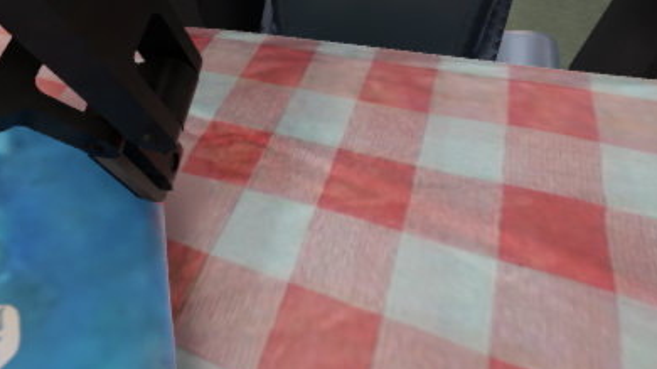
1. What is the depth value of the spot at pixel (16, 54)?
Approximately 0.067 metres
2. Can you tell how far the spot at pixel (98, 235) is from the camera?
Approximately 0.101 metres
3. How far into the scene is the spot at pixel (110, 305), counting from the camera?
Approximately 0.092 metres
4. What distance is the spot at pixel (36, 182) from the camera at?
Approximately 0.100 metres
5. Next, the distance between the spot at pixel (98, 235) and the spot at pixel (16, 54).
Approximately 0.054 metres
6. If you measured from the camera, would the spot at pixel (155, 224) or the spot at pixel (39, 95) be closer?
The spot at pixel (39, 95)
